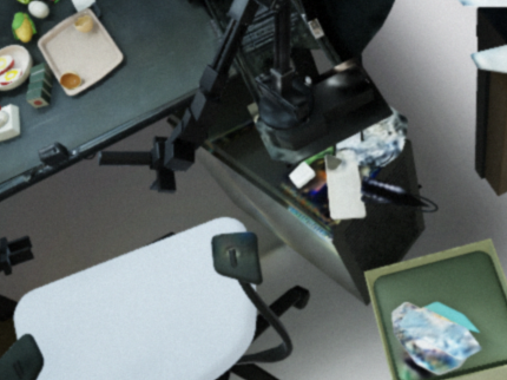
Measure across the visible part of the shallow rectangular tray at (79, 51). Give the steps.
Real size: about 14.8 cm
Edges: (52, 69), (107, 33)
Apparent size = sqrt((107 - 52)^2 + (69 - 33)^2) = 66 px
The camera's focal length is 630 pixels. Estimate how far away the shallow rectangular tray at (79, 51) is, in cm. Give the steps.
Distance = focal length * real size / apparent size = 630 * 14.8 / 66 = 141.3 cm
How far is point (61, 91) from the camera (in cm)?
140.5
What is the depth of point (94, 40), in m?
1.45
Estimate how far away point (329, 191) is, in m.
1.29
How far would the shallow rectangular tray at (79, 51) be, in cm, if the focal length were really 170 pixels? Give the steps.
Distance = focal length * real size / apparent size = 170 * 14.8 / 66 = 38.1 cm
